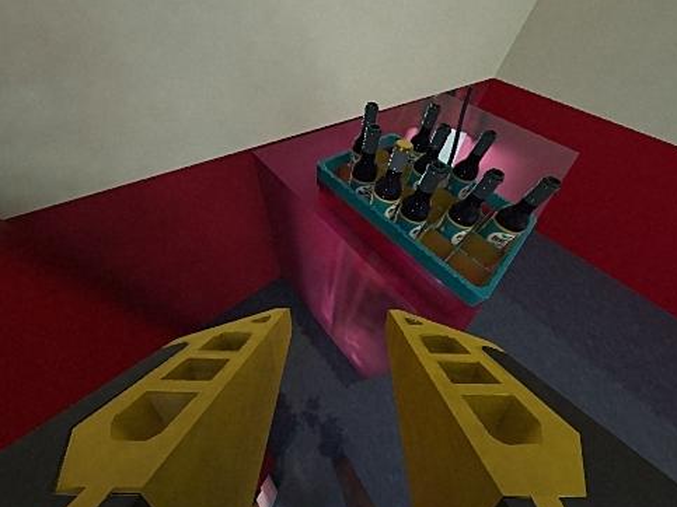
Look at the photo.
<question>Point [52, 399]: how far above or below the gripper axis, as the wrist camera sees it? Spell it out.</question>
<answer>Down by one hundred ninety-three millimetres.</answer>
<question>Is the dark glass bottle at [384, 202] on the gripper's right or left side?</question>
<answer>Right.</answer>
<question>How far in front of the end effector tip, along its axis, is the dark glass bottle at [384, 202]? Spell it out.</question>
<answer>Three hundred four millimetres.</answer>
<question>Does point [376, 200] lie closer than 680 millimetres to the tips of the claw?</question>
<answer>Yes.</answer>
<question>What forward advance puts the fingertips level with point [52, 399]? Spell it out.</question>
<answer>Seventy-two millimetres.</answer>
